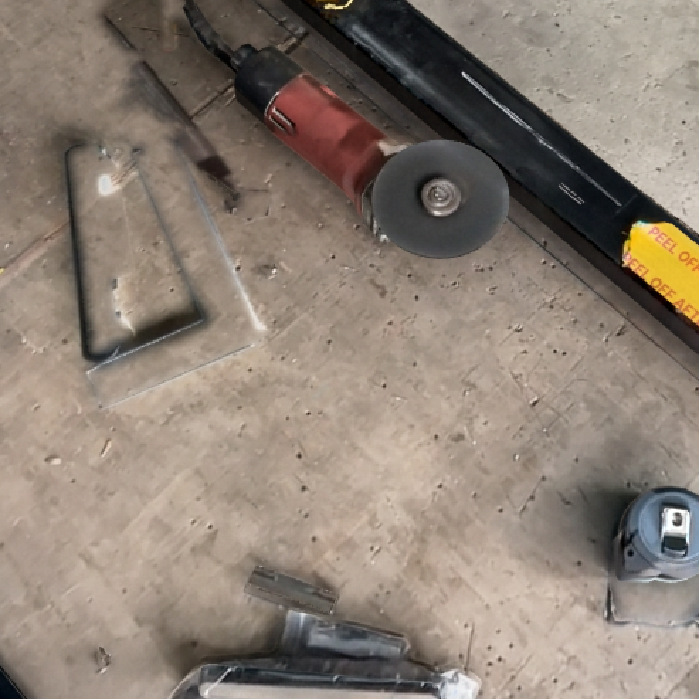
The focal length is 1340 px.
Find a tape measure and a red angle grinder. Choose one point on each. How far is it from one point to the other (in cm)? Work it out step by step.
Tape measure: at (672, 529), depth ≈ 93.9 cm
Red angle grinder: at (393, 177), depth ≈ 102.0 cm
Difference in the image plane ≈ 31.6 cm
Depth difference = 102.0 - 93.9 = 8.1 cm
Total distance = sqrt(difference in the image plane^2 + depth difference^2) = sqrt(31.6^2 + 8.1^2) = 32.6 cm
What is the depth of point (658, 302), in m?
1.010
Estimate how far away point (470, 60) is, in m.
1.095
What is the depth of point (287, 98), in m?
1.075
